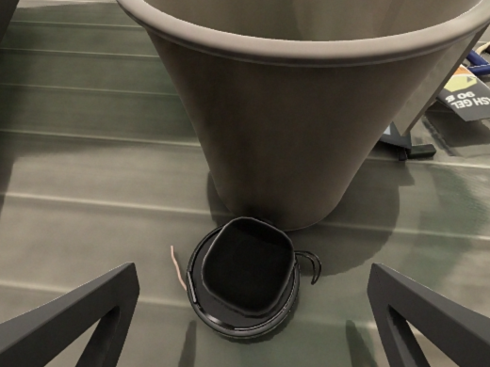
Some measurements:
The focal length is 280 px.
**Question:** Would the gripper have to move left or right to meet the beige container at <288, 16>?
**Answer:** Right

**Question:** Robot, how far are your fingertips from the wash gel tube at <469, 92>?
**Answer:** 0.240 metres

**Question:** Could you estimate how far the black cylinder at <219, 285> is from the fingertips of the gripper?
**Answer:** 0.043 metres

